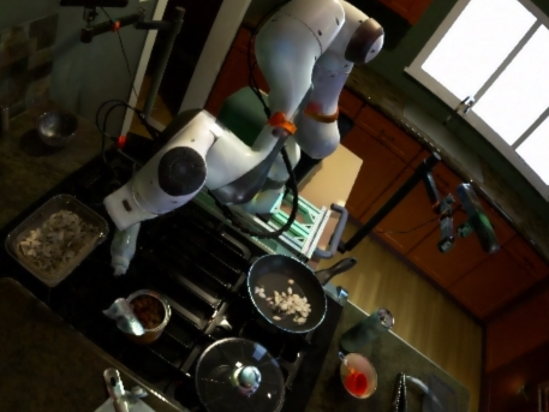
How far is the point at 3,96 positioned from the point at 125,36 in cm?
56.4

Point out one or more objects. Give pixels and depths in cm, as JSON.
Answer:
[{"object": "black pan", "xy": [270, 266], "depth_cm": 91.2}, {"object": "glass lid", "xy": [230, 384], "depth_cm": 65.8}, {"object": "clear plastic container", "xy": [85, 214], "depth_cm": 71.4}, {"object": "grate", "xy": [220, 232], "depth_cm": 96.5}]

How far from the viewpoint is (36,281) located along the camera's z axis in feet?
2.239

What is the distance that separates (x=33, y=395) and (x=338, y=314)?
2.573ft

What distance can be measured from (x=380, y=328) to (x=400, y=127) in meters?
1.729

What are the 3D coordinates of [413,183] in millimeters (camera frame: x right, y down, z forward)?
(420, -77, 1130)

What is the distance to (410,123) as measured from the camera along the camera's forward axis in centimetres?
229.8

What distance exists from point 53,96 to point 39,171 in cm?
37.3

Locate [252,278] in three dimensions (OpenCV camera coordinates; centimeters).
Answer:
(-4.8, 16.2, 86.4)

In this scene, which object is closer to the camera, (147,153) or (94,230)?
(147,153)

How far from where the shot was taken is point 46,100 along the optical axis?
3.417 feet

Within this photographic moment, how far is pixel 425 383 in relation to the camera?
100.1cm

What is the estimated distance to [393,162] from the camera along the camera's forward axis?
2434 mm

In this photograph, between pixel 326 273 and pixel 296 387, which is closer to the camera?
pixel 296 387

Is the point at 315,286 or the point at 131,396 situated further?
the point at 315,286

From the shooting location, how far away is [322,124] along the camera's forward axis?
0.949m

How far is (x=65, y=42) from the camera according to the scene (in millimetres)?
990

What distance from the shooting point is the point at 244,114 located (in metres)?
1.222
